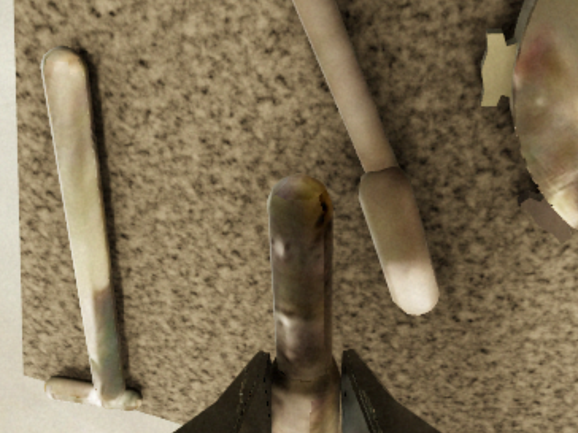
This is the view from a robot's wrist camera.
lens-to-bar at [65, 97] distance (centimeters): 16.6
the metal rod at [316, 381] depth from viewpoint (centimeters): 13.4
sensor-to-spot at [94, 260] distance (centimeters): 20.1
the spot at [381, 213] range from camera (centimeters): 16.1
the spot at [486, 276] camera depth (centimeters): 18.8
